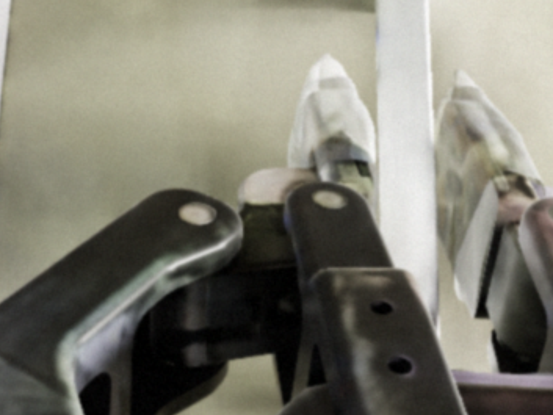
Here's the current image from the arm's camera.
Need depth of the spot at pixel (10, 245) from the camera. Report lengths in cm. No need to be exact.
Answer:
20
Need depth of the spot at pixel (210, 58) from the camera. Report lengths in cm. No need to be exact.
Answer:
20
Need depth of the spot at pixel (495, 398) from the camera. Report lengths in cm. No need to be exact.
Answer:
10
